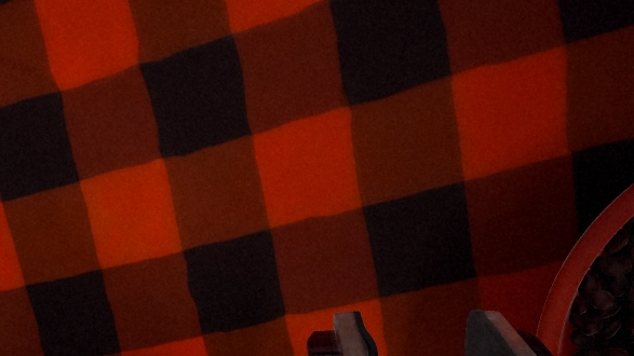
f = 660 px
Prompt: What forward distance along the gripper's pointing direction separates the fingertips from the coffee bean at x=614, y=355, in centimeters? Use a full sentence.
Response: To be level with the coffee bean at x=614, y=355, the gripper must still advance 6.0 cm.

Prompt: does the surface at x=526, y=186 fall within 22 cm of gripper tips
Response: yep

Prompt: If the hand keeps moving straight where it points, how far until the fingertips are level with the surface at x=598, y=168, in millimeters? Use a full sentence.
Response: The axial distance from the jaws to the surface at x=598, y=168 is 92 mm.

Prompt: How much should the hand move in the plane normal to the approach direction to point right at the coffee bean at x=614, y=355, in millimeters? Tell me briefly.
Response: Shift 85 mm right and 32 mm down.

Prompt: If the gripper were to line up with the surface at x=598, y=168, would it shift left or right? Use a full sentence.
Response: To center on the surface at x=598, y=168, the arm must translate right.

